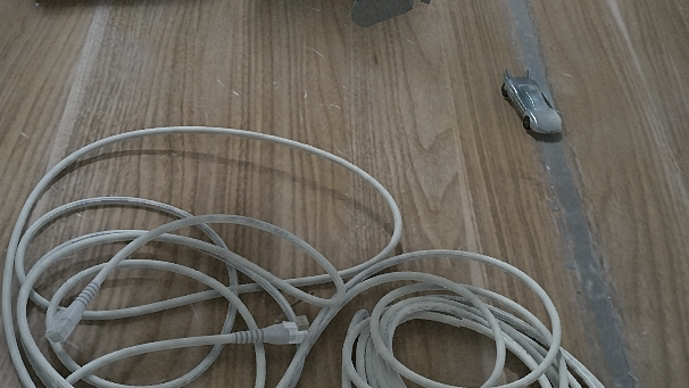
How far would I have to move to get from the toy car near [547, 118] to the spot at [81, 22] in a straight line? In centimetres, please. Answer: 36.4 cm
How far would I have to move to get from the white cable near [291, 335] to the spot at [470, 35] in a straight line? In centimetres, please. Answer: 43.6 cm
How far would I have to move to get from the spot at [356, 27] to the spot at [532, 204] in a straight line? In centimetres, please. Answer: 24.1 cm
How far would I have to move to get from the spot at [91, 340] to the spot at [553, 6] in a straight line? In centimetres, please. Answer: 60.2 cm
depth of the white cable near [291, 335]
In centimetres, please. Answer: 69.5 cm
